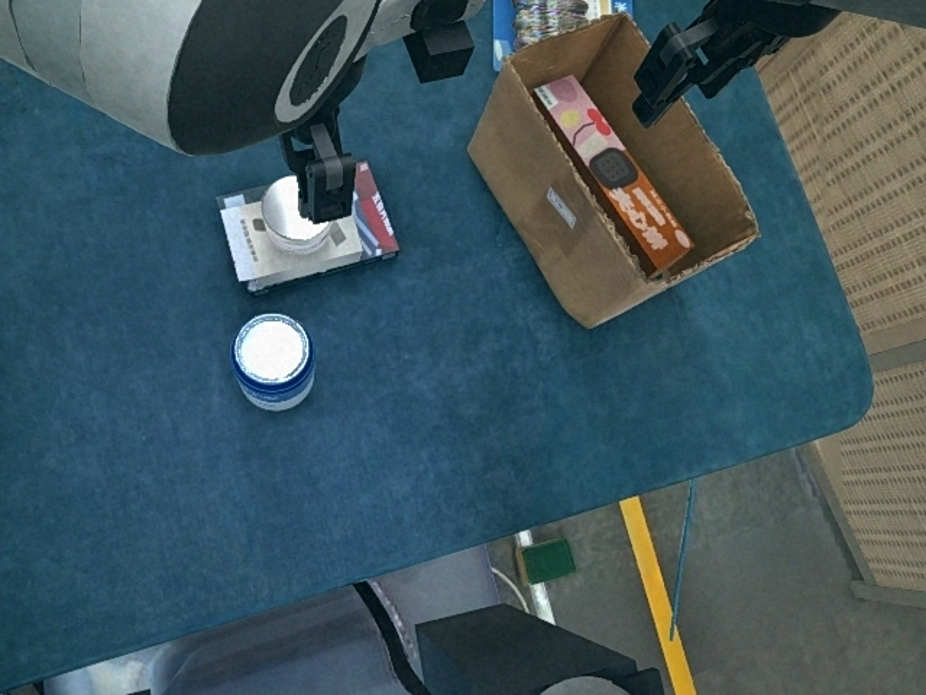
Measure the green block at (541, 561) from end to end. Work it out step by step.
Physical size: about 10.2 cm
Edges: (520, 567), (571, 554)
Apparent size = sqrt((571 - 520)^2 + (567 - 554)^2) = 53 px
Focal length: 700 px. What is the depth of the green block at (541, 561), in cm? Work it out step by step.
Depth = focal length * physical size / apparent size = 700 * 10.2 / 53 = 134.7 cm
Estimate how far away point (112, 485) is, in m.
0.577
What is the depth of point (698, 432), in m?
0.706
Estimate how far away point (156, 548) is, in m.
0.574
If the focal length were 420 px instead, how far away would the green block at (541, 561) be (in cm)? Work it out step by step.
Depth = focal length * physical size / apparent size = 420 * 10.2 / 53 = 80.8 cm
